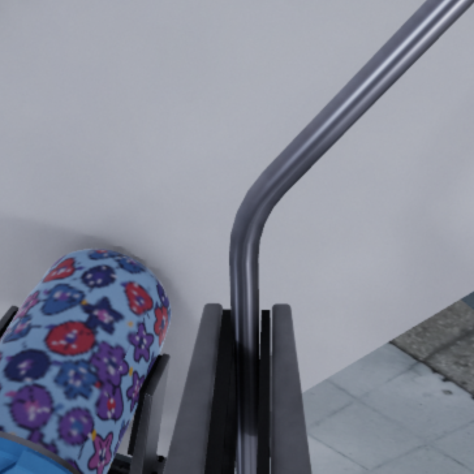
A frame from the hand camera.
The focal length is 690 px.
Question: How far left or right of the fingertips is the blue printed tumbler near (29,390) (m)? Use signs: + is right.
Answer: -0.101

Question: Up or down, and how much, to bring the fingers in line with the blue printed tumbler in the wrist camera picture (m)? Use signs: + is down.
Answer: 0.103

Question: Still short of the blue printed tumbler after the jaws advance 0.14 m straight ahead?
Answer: No.

